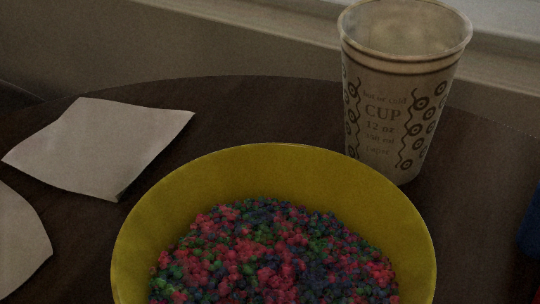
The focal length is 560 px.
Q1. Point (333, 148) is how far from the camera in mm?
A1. 470 millimeters

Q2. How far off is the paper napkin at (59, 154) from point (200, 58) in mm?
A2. 677 millimeters

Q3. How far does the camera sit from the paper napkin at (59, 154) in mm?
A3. 462 millimeters

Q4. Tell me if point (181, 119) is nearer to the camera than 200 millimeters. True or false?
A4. false

